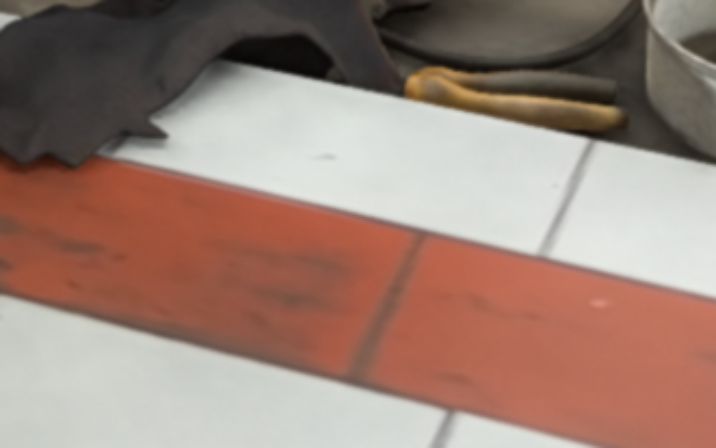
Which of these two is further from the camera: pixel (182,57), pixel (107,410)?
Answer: pixel (182,57)
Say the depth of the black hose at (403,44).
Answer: 42.3 inches
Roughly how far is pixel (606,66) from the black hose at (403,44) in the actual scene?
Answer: 4.3 inches
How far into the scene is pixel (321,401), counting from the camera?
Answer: 31.6 inches
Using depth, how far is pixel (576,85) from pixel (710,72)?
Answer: 3.5 inches
